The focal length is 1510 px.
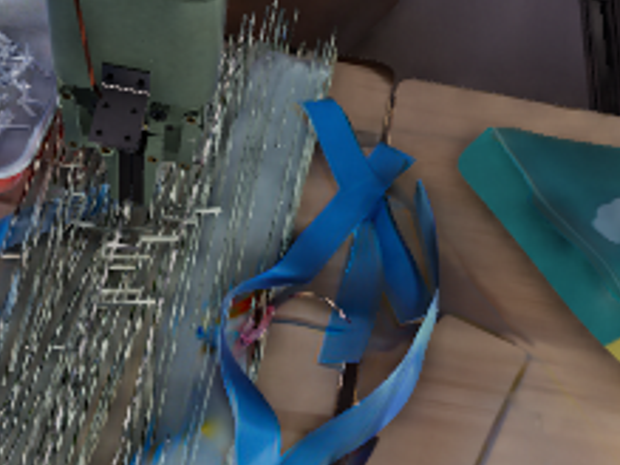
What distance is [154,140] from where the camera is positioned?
0.94m

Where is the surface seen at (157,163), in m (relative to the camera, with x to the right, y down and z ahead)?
(-0.093, -0.043, 0.961)

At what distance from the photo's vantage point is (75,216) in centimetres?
101.1

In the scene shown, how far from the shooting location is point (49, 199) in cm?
100.9

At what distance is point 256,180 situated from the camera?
1.04 metres

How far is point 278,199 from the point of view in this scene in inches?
40.31

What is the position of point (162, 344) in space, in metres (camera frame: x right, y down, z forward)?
(-0.089, 0.068, 0.962)

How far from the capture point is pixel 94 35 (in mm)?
868

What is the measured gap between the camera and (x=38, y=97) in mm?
1070

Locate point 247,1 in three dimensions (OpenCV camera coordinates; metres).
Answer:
(-0.060, -0.226, 1.499)

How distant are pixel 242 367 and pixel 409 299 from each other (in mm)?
121

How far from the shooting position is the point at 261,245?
3.311 ft

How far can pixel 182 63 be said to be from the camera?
0.87m
